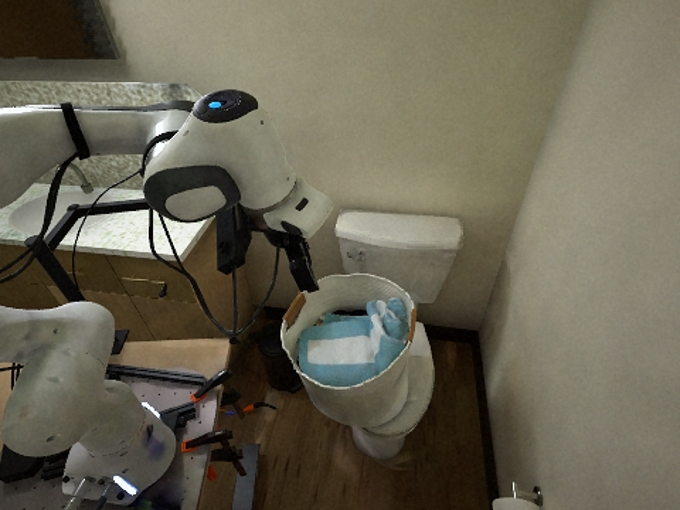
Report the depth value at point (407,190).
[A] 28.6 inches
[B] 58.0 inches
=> B
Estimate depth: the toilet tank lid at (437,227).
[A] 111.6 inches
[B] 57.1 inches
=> B
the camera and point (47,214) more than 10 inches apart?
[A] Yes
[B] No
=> A
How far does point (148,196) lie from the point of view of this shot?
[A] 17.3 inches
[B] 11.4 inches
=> A
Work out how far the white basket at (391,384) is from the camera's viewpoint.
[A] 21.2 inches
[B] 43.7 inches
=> B
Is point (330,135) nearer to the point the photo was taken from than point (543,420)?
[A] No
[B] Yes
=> A
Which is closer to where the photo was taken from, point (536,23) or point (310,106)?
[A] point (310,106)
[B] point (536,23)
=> B
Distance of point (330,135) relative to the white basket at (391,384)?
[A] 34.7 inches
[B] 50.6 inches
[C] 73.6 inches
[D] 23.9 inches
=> A
